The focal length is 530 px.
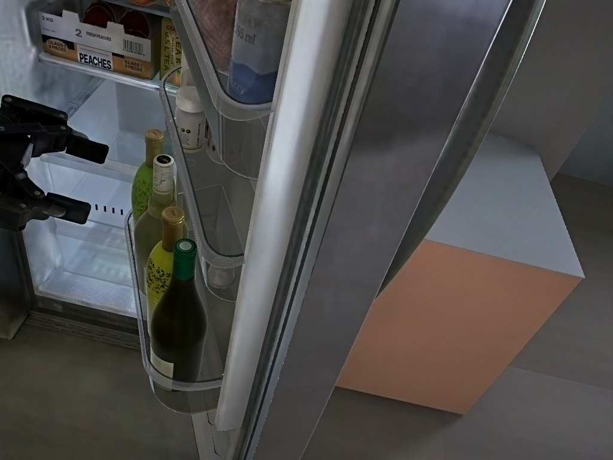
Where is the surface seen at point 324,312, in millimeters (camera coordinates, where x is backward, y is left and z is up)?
(-611, -20, -95)

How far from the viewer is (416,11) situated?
0.374 metres

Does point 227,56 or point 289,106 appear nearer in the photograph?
point 289,106

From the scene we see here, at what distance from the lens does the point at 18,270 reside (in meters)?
1.374

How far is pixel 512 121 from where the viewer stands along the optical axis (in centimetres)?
155.7

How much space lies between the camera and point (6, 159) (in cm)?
45.5

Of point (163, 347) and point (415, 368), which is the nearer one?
point (163, 347)

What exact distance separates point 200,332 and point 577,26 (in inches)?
48.70

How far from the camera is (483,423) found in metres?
1.627

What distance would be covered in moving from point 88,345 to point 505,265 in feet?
3.781

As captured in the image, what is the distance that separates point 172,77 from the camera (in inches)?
46.53

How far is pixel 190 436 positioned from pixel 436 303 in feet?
2.397

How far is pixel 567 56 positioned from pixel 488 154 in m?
0.319

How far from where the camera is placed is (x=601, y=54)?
4.557 feet

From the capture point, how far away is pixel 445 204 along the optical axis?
1.836 ft

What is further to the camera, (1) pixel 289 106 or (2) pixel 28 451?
(2) pixel 28 451

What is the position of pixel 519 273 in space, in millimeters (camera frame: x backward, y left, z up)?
(-1210, -486, -99)
